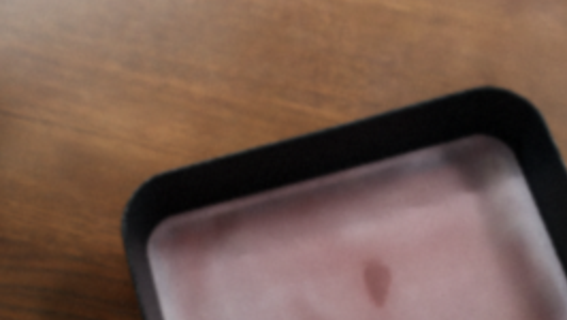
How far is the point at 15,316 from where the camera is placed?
0.43m

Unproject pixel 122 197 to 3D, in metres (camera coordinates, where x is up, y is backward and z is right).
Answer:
(-0.017, -0.459, -0.075)

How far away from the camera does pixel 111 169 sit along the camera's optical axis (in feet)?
1.53

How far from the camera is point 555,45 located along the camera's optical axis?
19.37 inches

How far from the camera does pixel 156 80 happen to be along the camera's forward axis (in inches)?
19.09

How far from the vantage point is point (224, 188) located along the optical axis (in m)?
0.43

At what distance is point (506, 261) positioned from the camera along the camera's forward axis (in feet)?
1.42

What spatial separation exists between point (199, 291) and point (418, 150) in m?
0.12

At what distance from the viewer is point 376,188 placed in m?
0.45

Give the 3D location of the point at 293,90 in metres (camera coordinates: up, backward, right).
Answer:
(0.033, -0.482, 0.004)

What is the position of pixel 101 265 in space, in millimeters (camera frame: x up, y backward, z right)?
(-48, -445, -82)

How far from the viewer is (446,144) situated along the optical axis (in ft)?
1.49

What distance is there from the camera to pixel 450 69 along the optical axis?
48.7cm
